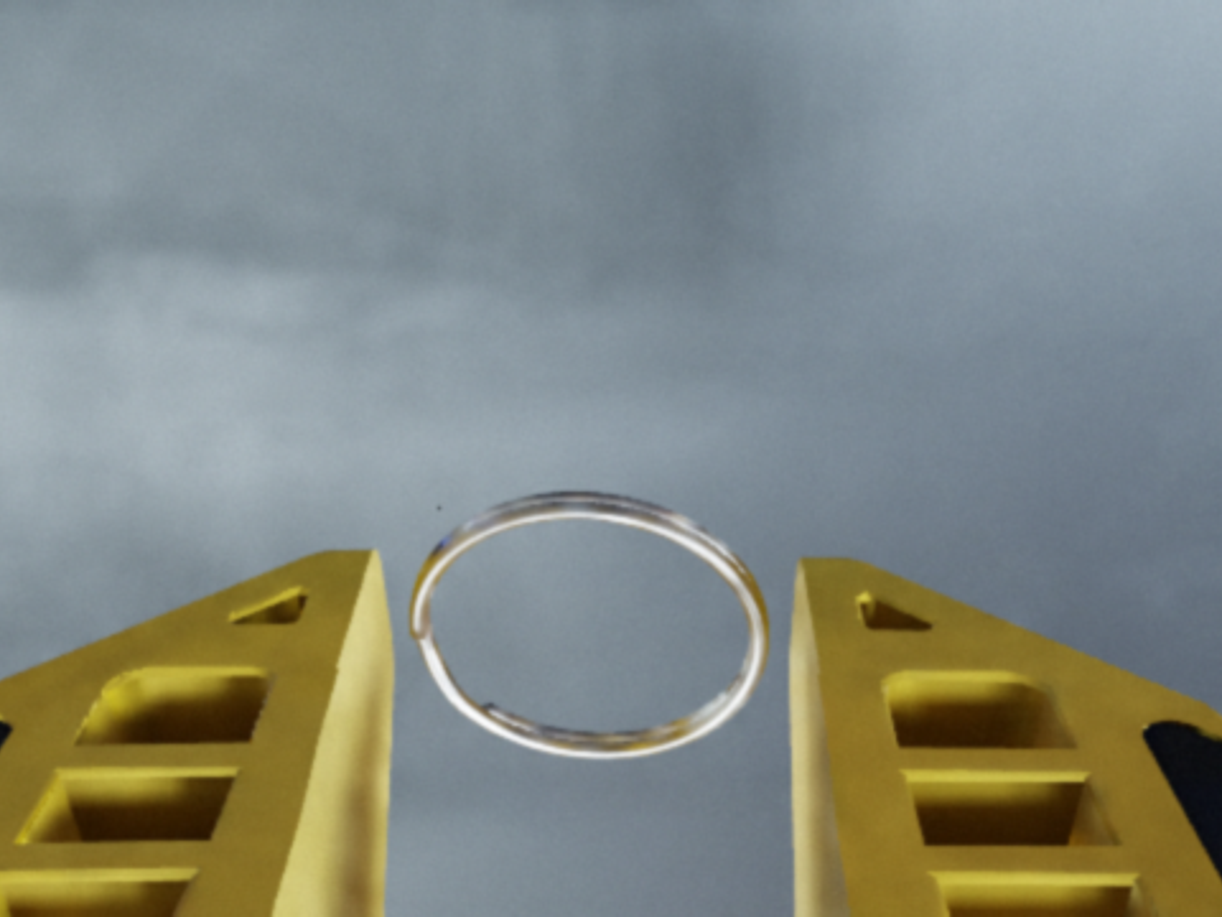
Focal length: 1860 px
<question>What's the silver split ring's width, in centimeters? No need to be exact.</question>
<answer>3 centimeters</answer>
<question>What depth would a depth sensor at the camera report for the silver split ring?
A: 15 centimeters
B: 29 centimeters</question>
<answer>A</answer>
